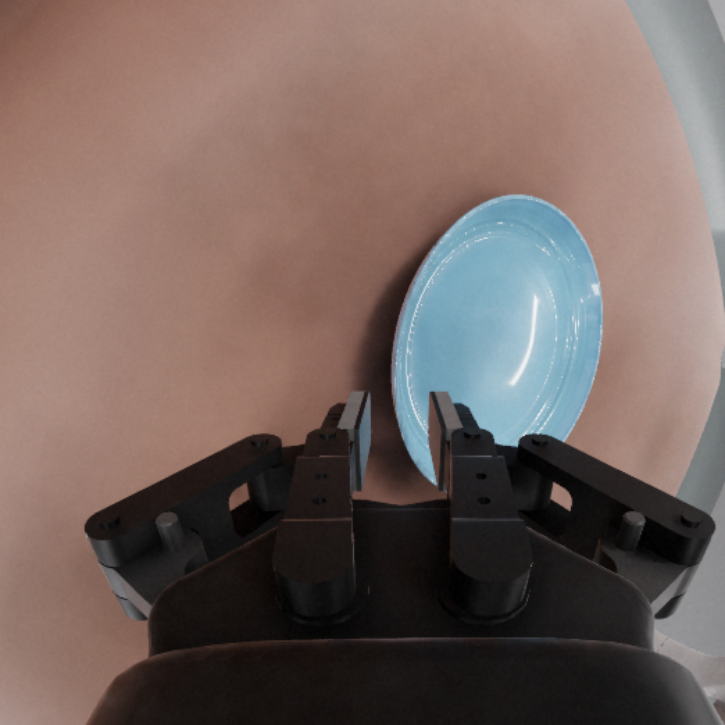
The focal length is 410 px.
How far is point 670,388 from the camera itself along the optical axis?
0.479 meters

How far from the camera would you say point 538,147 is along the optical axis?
250mm

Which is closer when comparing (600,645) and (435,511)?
(600,645)

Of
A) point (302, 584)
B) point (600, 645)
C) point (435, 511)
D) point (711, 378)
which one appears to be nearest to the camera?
point (600, 645)

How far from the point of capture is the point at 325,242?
7.69 inches

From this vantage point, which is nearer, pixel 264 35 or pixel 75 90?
pixel 75 90

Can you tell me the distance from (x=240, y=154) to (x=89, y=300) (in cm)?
9.4

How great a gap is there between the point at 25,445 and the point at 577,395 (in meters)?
0.365

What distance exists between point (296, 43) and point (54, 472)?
0.242m

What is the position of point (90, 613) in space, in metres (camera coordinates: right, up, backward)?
(-0.161, -0.147, -0.169)

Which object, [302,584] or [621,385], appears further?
[621,385]

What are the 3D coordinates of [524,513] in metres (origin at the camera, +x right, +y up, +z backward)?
(0.044, -0.043, -0.102)

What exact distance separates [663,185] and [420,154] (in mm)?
383

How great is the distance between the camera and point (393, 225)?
0.211 meters

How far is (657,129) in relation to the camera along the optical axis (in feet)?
1.130

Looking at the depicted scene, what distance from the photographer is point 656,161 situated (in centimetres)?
35.0

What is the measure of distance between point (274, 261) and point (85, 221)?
0.300 feet

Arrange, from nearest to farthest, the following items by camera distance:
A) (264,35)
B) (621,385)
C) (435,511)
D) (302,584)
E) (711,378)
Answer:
(302,584) < (435,511) < (264,35) < (621,385) < (711,378)

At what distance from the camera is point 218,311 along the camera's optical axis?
178 millimetres

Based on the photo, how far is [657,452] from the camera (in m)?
0.509

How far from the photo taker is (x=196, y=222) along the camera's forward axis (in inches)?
6.46

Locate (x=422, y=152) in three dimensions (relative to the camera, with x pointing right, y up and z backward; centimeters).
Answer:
(3.3, 12.0, -20.8)

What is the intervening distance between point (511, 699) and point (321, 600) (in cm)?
3.9
